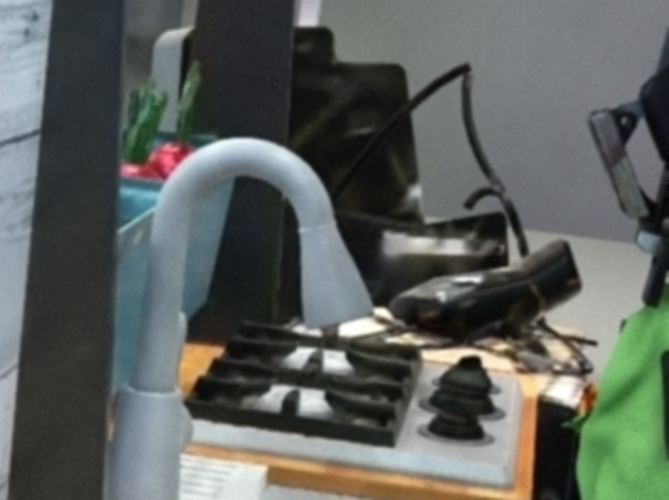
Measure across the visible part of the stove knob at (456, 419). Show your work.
Physical size ≈ 3.0 cm
Edge pixels: (436, 415), (481, 426)
Apparent size = √((481 − 436)² + (426 − 415)²) = 46 px
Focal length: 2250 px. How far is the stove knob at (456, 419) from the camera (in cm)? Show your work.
Distance from the camera = focal length × physical size ÷ apparent size = 2250 × 3.0 ÷ 46 = 146.7 cm
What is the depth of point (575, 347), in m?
2.286
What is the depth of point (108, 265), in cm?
105.1
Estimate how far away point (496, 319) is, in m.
2.336
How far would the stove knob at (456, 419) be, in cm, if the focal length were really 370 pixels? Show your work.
Distance from the camera = focal length × physical size ÷ apparent size = 370 × 3.0 ÷ 46 = 24.1 cm
